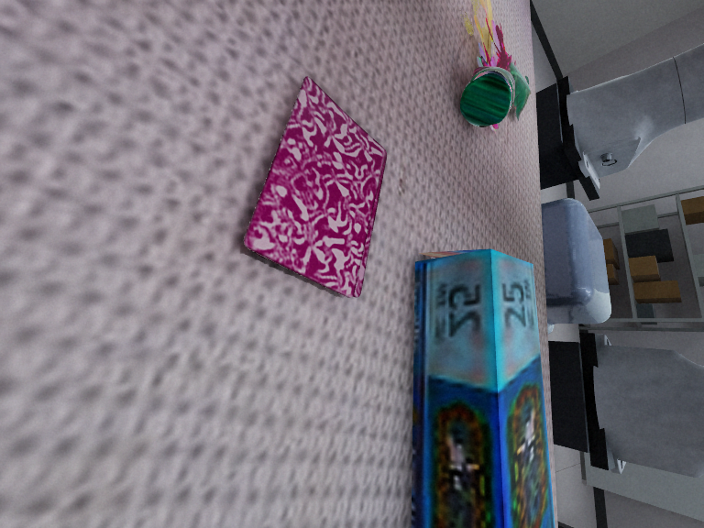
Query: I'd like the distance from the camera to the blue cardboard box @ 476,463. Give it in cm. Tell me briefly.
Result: About 13.2 centimeters.
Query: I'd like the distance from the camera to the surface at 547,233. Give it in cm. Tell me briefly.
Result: About 55.6 centimeters.
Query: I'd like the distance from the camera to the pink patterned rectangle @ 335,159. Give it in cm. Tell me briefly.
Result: About 14.0 centimeters.
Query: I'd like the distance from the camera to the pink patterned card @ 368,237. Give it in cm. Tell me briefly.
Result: About 15.1 centimeters.
